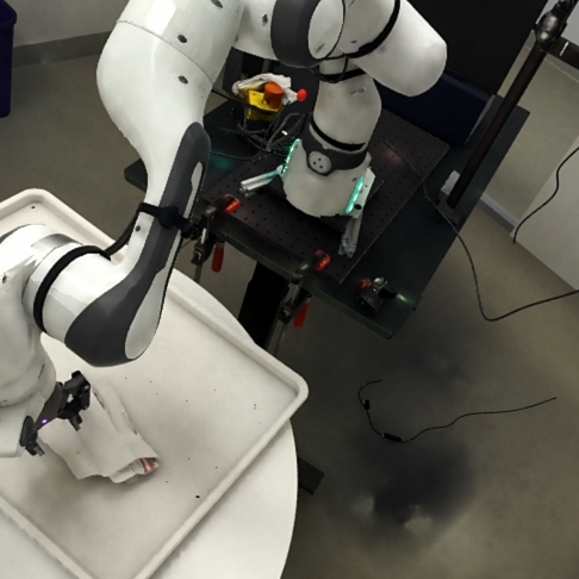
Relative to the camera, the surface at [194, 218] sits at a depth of 119.8 cm.
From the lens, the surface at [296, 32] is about 69.0 cm away.
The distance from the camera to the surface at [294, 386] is 107.1 cm.
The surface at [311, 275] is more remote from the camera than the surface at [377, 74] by 18.3 cm.
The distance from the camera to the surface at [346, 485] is 178.6 cm.
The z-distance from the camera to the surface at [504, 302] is 247.1 cm.
